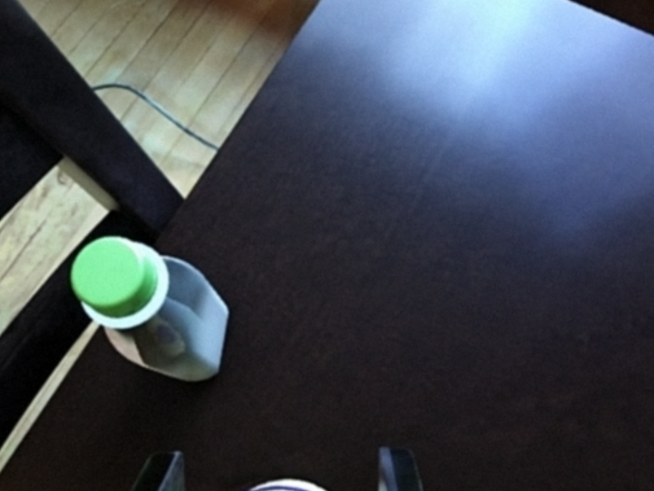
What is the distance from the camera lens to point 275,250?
37.6cm

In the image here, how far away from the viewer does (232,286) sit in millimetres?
370

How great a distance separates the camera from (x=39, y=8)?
129.8 cm

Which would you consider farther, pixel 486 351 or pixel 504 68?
pixel 504 68

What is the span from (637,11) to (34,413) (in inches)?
50.30

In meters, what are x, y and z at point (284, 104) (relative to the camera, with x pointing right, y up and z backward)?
(-0.029, 0.097, -0.405)

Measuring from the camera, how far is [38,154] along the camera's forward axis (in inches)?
12.31

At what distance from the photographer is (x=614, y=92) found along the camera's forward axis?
411mm

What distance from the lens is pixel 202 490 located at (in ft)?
1.112

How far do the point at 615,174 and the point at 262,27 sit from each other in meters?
1.053

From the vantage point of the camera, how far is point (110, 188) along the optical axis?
1.186 ft

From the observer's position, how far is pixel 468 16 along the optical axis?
42.7 cm

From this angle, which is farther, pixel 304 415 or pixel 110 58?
pixel 110 58

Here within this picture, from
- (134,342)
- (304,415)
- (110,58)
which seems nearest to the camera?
(134,342)

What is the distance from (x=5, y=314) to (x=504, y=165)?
1.011m

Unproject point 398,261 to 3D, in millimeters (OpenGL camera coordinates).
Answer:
(44, -9, -376)

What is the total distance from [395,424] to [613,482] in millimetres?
121
